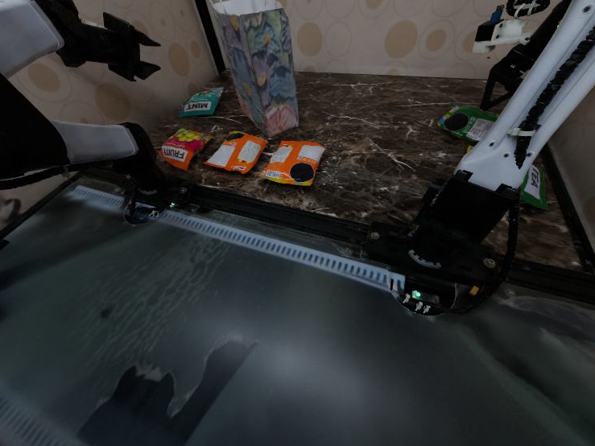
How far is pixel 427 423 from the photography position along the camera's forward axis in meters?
0.27

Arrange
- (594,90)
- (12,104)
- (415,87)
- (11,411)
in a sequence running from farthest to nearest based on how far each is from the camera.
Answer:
(415,87), (594,90), (11,411), (12,104)

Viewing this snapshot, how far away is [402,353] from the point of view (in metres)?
0.31

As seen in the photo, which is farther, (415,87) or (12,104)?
(415,87)

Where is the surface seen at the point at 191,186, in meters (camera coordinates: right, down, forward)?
(-0.254, -0.086, 0.517)

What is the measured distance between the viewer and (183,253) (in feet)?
1.43

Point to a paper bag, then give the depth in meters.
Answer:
(261,87), 0.555 meters

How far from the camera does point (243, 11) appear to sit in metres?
0.59

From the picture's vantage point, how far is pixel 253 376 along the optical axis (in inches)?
12.09

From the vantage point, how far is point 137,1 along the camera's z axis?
2.234 ft

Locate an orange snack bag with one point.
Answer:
[292, 169]

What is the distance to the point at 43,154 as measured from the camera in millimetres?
222

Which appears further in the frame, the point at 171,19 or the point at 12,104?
the point at 171,19

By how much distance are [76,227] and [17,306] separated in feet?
0.59

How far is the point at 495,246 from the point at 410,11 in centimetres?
79.9

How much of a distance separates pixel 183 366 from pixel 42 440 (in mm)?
189

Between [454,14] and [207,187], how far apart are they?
36.28 inches

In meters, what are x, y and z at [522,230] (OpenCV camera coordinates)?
(0.417, 0.015, 0.418)

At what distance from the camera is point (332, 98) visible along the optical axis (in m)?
0.77
